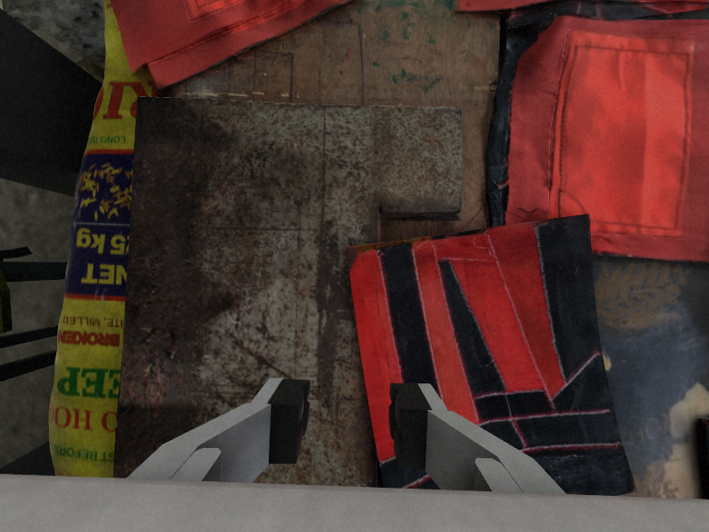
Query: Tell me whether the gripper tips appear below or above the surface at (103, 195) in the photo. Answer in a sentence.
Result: The gripper tips appear below the surface at (103, 195) in the photo.
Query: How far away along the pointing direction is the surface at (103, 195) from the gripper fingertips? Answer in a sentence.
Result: The approach depth from the fingertips to the surface at (103, 195) is about 5.2 in.
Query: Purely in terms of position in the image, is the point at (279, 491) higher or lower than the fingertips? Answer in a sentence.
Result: In the image, the point at (279, 491) appears lower than the fingertips.
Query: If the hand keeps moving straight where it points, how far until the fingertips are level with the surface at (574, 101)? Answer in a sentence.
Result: The along-axis distance from the fingertips to the surface at (574, 101) works out to 4.2 in.
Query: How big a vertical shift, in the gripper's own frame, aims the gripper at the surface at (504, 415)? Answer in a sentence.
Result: To bring the jaws onto the surface at (504, 415) vertically in the wrist view, the gripper should travel 3.3 in down.
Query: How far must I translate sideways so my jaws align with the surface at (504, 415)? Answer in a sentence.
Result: To be in line with the surface at (504, 415), the fingertips should slide 5.4 in right.
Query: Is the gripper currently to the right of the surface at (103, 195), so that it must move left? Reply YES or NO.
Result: YES.
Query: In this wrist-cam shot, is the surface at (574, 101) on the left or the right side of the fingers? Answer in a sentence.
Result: In this image, the surface at (574, 101) sits on the gripper's right.
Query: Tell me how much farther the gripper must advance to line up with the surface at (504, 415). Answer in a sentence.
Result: Depth-wise, along the approach, the surface at (504, 415) lies in front of the fingers by 4.2 in.
